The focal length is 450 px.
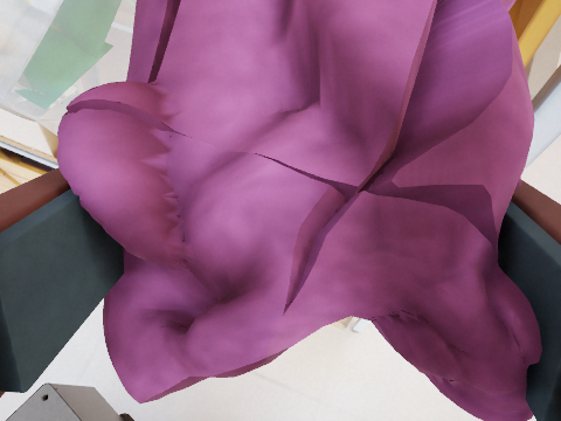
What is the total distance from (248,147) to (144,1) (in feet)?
0.111

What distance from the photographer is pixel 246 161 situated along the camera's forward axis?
7.0cm

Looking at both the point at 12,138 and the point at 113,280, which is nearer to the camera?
the point at 113,280

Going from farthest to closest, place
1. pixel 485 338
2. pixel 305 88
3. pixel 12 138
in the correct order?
pixel 12 138, pixel 305 88, pixel 485 338

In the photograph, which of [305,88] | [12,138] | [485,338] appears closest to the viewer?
[485,338]

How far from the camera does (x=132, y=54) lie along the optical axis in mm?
84

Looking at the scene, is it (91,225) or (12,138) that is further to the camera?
(12,138)

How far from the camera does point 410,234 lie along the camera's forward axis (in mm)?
62

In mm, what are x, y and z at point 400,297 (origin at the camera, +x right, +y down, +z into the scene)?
(17, 13, 65)

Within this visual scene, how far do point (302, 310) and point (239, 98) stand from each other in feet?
0.112

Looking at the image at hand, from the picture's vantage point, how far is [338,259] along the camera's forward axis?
6.6 cm

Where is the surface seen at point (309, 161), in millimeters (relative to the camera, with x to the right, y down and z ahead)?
(4, -7, 70)

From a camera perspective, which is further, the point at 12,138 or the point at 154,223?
the point at 12,138

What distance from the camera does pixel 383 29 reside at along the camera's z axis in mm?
62

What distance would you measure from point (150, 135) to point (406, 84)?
0.127ft

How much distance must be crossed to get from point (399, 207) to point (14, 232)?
4.9 cm

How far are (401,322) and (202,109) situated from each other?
0.044 meters

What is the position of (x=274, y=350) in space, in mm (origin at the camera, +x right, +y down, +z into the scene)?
(-1, 23, 74)

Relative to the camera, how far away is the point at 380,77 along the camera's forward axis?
0.062m

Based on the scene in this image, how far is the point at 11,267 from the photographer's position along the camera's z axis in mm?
54

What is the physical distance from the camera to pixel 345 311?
0.071 meters

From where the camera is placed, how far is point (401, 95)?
62 mm

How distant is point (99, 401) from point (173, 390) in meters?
1.023
